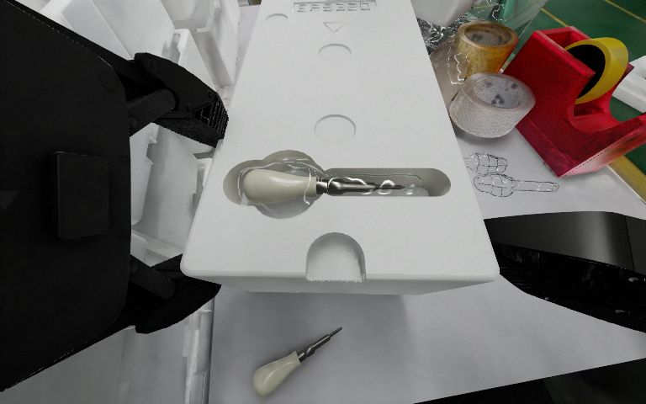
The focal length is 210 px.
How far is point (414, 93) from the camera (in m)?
0.165
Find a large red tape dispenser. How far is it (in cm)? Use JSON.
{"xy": [560, 74], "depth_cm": 30.4}
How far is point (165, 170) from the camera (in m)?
0.257
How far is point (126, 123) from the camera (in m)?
0.067
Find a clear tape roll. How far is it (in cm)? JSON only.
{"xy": [501, 93], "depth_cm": 36.1}
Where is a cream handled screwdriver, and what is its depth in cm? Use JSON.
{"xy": [263, 387], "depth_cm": 20.2}
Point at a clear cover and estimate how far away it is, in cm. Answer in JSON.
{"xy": [503, 184], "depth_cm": 31.3}
